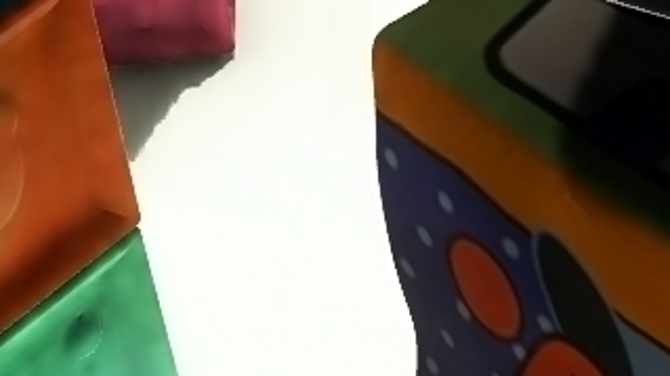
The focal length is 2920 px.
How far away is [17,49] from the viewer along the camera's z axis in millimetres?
463

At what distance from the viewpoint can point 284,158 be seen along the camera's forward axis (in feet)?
1.943

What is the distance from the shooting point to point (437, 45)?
34.3cm

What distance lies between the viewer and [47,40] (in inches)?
18.40

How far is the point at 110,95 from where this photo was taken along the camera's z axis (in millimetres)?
478

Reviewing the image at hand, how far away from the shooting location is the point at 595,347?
1.095ft

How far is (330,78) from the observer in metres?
0.611

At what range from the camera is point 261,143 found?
0.597 metres

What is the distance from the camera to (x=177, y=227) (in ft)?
1.902
